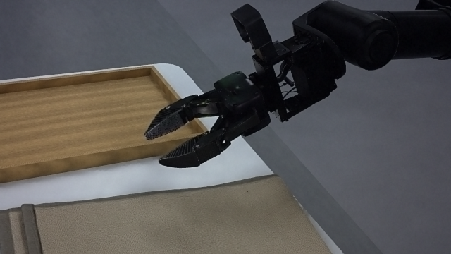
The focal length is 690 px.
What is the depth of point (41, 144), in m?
1.068
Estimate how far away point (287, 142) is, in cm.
267.4
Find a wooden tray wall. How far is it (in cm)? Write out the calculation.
Location: (119, 156)
Edge pixels: (101, 148), (103, 165)
Size in pixels = √((103 − 101)² + (165 − 148)²) = 17 px
True size ≈ 2.7 cm
Distance = focal length × true size / size in pixels = 690 × 2.7 / 17 = 109.6 cm
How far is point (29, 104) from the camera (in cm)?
117.3
